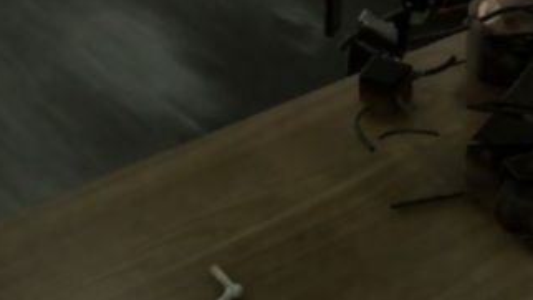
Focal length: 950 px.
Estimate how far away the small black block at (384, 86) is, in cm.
84.8
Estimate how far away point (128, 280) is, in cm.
60.5
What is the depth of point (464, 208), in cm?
69.3
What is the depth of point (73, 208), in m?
0.667
